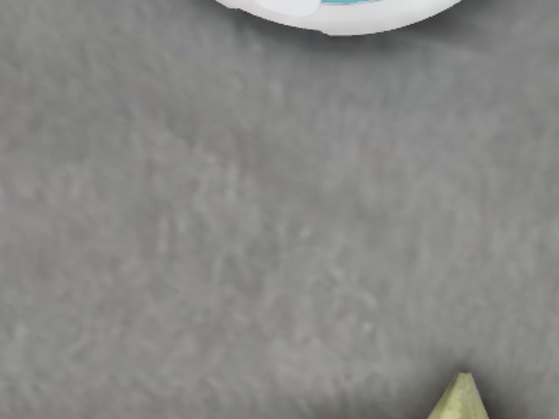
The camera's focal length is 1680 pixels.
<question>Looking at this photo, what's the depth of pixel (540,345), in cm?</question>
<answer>Depth: 32.1cm.</answer>
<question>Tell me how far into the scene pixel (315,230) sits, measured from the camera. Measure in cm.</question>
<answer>The depth is 32.1cm.</answer>
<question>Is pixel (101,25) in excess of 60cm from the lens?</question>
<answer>No</answer>
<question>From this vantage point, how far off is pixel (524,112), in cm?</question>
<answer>Close to 30.9cm.</answer>
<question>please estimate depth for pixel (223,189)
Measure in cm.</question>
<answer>Roughly 32.1cm.</answer>
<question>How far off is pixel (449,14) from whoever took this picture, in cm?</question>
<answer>30.5cm, roughly.</answer>
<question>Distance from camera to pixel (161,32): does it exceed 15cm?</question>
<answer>Yes</answer>
